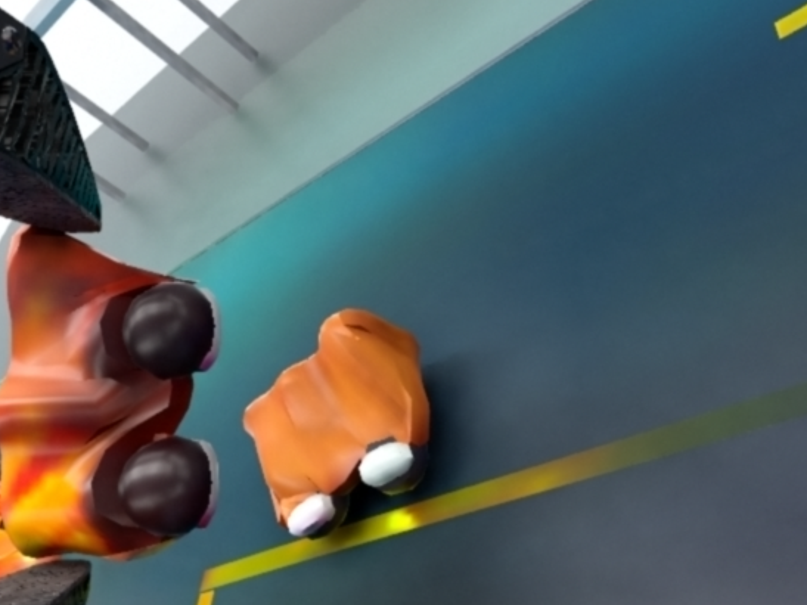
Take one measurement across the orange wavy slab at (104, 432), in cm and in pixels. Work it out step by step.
Real size ≈ 6.4 cm
Opposite edges: (102, 557), (107, 255)
Size in the image = √((107 - 102)² + (557 - 255)²) = 302 px
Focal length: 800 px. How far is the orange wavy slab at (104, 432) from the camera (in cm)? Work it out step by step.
Distance from the camera = focal length × real size / size in the image = 800 × 6.4 / 302 = 17.0 cm
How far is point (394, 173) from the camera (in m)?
0.354
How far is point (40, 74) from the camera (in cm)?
14.9
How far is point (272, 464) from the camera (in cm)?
24.8
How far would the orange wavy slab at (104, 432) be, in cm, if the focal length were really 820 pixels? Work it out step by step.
Distance from the camera = focal length × real size / size in the image = 820 × 6.4 / 302 = 17.4 cm
